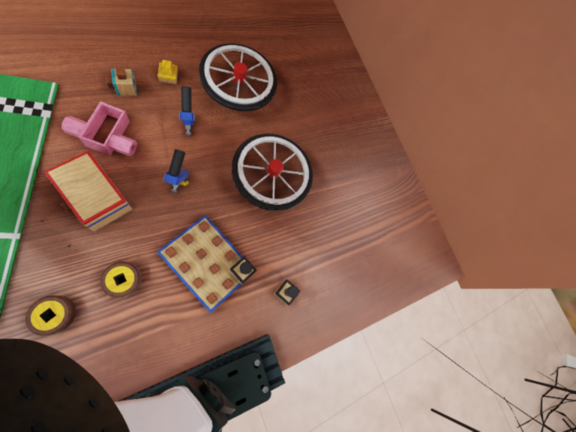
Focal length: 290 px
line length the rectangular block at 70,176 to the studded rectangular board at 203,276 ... 24.0 cm
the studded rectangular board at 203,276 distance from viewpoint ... 45.6 cm
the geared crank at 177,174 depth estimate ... 43.8 cm
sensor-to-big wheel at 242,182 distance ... 48.4 cm
